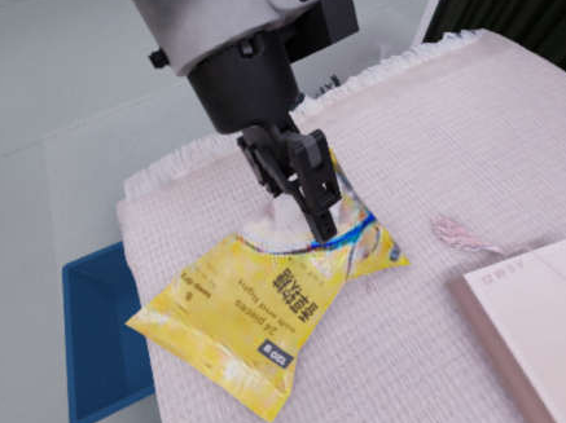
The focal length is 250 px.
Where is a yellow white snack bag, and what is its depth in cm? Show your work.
Location: (277, 287)
Edges: (199, 371), (369, 210)
Size in the image = sqrt((369 - 199)^2 + (371 - 210)^2) = 234 px
True size: about 23.8 cm
Depth = focal length * true size / size in the image = 250 * 23.8 / 234 = 25.4 cm
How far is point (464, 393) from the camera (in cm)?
24.3
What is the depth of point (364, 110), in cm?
41.0
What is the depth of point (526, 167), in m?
0.344
